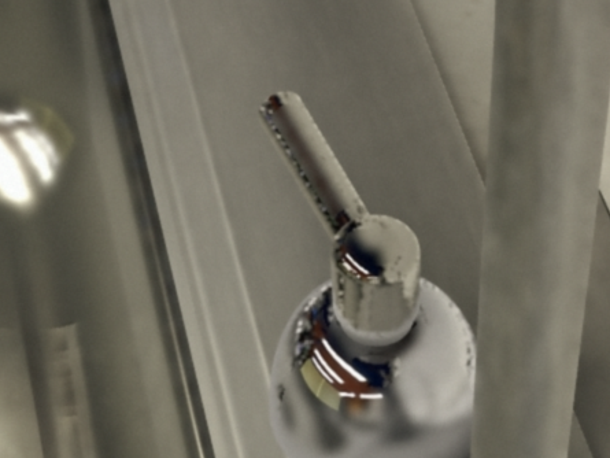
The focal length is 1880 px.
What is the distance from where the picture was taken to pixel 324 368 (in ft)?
1.492

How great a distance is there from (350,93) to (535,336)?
0.273m

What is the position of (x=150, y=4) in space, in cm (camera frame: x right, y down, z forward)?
(-5.0, -7.2, 60.2)

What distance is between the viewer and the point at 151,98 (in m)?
0.579

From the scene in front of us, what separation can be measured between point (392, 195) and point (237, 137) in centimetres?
5.1

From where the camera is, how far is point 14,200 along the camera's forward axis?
0.717 metres

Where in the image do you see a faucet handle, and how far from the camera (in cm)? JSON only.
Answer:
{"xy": [358, 236], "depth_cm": 43.9}

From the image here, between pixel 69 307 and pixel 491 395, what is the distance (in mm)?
380

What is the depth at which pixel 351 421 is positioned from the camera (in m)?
0.454

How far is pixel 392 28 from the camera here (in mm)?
583

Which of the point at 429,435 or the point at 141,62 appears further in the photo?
the point at 141,62

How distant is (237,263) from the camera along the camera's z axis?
52.3 centimetres

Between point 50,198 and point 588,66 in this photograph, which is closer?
point 588,66

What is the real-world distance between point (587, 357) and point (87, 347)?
0.720 ft

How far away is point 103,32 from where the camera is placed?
0.602m

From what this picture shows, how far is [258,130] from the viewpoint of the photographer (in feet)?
1.825

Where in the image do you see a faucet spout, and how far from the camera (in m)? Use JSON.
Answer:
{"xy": [566, 84], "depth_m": 0.259}

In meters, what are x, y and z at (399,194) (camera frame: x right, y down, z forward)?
(0.027, -0.010, 0.537)

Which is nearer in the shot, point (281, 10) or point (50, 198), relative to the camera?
point (281, 10)
